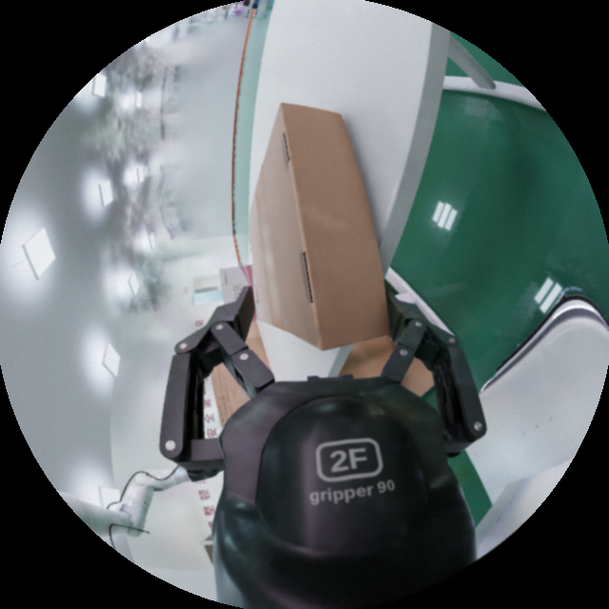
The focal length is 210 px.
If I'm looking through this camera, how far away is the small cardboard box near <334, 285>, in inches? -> It's roughly 4.6 in from the lens.
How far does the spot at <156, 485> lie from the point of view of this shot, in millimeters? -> 415 mm or so.
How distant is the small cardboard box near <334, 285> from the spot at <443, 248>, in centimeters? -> They're about 75.9 cm apart.
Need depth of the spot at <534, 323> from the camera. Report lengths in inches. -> Roughly 14.1 in from the viewpoint.
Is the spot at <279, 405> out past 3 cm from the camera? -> yes
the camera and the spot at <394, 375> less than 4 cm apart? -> no
